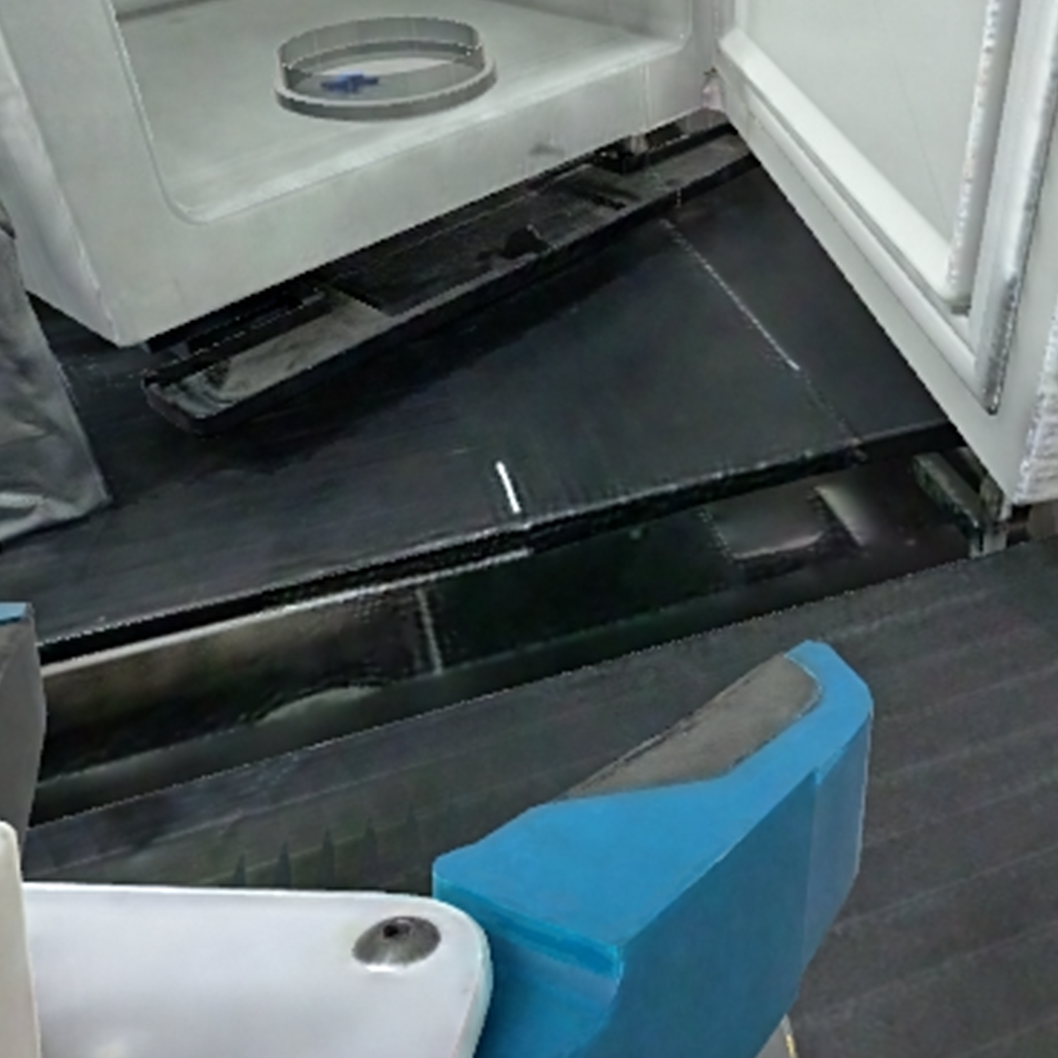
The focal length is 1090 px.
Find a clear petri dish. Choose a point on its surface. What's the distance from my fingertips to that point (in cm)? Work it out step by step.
Where the fingertips would meet: at (435, 659), depth: about 20.1 cm
Clear petri dish: at (399, 53), depth: about 50.8 cm
Ahead = object depth - fingertip depth = 50.8 - 20.1 = 30.7 cm
Right of the fingertips: about -8.2 cm
Down from the fingertips: about -23.6 cm
Distance = sqrt(ahead^2 + right^2 + down^2) = sqrt(30.7^2 + (-8.2)^2 + (-23.6)^2) = 39.6 cm
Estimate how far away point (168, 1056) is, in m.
0.08
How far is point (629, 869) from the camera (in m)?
0.11
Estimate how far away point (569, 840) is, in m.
0.12
